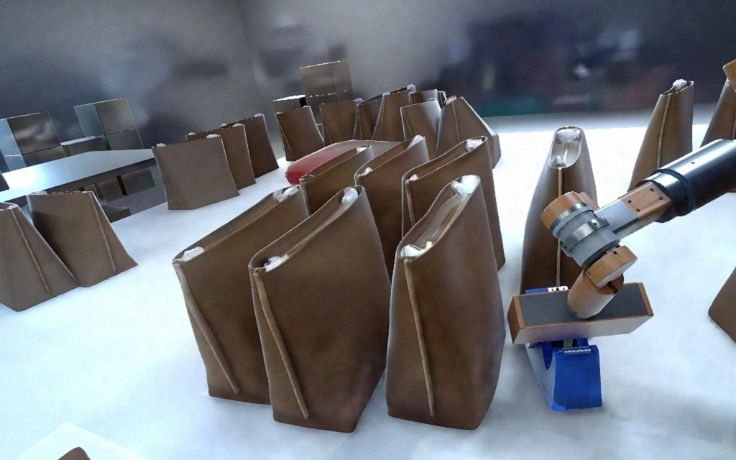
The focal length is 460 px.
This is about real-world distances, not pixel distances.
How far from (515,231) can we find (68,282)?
131.3cm

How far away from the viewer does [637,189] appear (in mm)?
484

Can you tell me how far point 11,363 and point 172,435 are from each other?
57.2 centimetres

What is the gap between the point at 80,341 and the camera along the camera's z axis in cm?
107.8

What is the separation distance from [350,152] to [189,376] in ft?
2.134

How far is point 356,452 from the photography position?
650mm

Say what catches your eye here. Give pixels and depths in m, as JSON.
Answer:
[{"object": "brown bag", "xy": [82, 244], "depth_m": 1.360}, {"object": "blue tape dispenser", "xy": [560, 371], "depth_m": 0.625}]

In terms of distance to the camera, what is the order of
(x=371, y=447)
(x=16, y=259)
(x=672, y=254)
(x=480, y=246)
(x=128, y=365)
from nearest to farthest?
(x=371, y=447) → (x=480, y=246) → (x=128, y=365) → (x=672, y=254) → (x=16, y=259)

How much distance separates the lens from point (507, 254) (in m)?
1.148

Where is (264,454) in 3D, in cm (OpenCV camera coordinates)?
(-15.2, 32.8, 67.3)

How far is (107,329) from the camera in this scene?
1.114 metres

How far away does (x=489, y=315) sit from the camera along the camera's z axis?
673 millimetres

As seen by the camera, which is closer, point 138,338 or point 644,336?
point 644,336

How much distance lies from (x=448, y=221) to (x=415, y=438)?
31.5 cm

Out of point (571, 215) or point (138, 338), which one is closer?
point (571, 215)

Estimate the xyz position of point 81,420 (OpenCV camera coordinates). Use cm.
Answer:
(-50.4, 33.5, 81.2)

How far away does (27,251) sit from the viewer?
1.283 meters

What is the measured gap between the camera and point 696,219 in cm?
116.3
